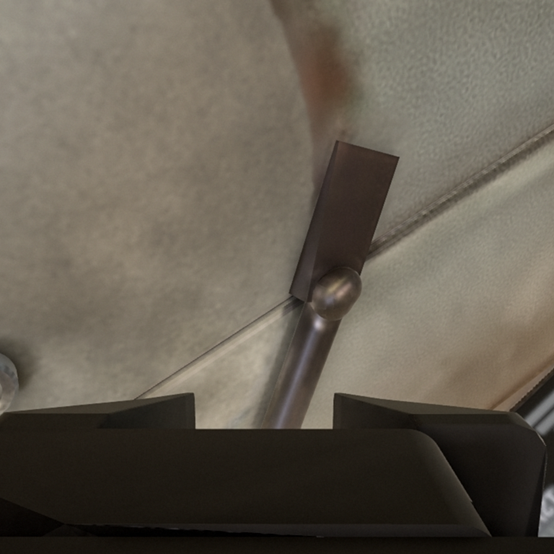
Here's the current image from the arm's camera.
(1) Can you tell me the distance from the gripper's fingers to the spot at column 231, row 254? No need to be exact.
Solution: 0.06 m
(2) Tell the distance of the fingers tips to the dark scraper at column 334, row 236. No need to be exact.
Solution: 0.07 m
(3) Is the spot at column 344, row 173 on the gripper's right or left side?
Solution: Right
(4) does the spot at column 153, row 86 fall within 0.04 m of gripper tips
(yes/no)
Solution: No
(5) Looking through the wrist camera, do I go up or down to face the spot at column 344, row 173 head-on?
Solution: Up
(6) What's the camera depth reading for the spot at column 344, row 173? No need to be exact.
Solution: 0.19 m
